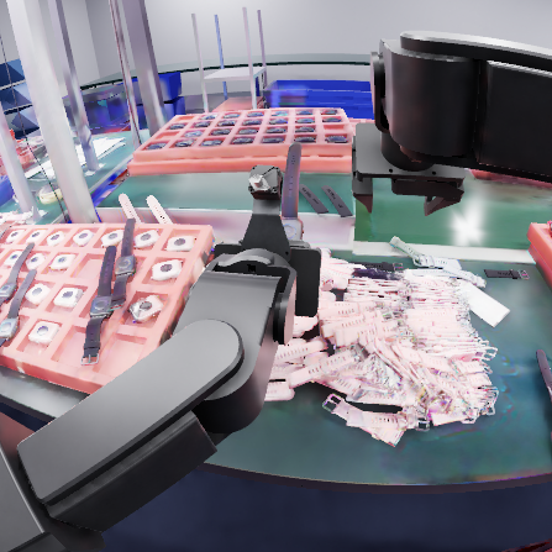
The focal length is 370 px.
Is the black watch near column 121, row 272 more distant from the camera than 38 cm? Write 1 for yes and 0 for no.
1

Is point column 213, row 204 more distant from the camera than 40 cm? Write 1 for yes and 0 for no.
1

Is point column 290, row 178 more distant from the camera than 100 cm? Write 1 for yes and 0 for no.
0

